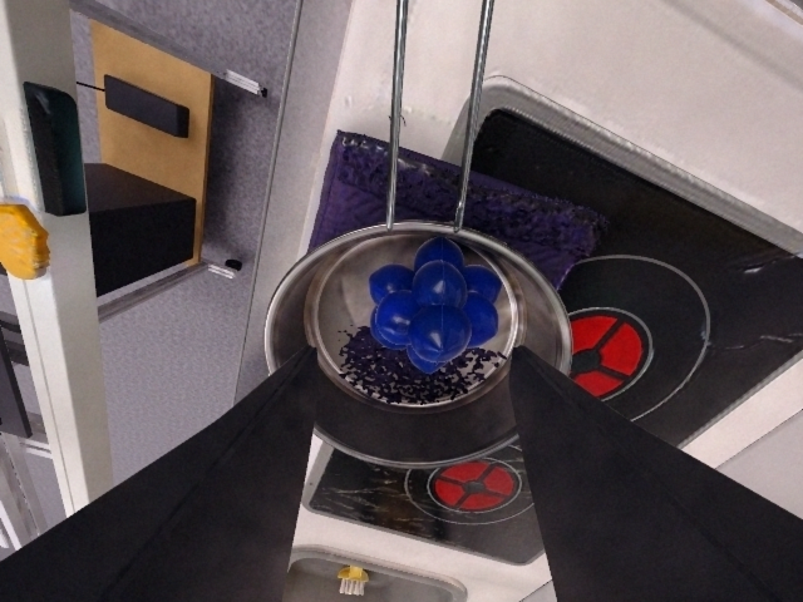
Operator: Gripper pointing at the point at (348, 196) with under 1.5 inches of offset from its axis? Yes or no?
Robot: No.
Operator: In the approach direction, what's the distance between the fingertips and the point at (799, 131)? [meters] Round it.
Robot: 0.05 meters in the pointing direction.
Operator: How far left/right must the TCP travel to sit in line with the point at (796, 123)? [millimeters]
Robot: Looks like 133 millimeters right.
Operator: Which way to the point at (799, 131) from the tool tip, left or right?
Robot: Right, no doubt.
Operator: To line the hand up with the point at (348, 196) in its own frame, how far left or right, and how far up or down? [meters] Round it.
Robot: Move 0.02 meters left and 0.04 meters up.
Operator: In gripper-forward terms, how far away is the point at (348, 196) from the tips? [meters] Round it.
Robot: 0.04 meters along the approach axis.
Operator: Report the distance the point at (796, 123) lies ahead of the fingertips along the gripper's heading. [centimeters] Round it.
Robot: About 5 centimeters.
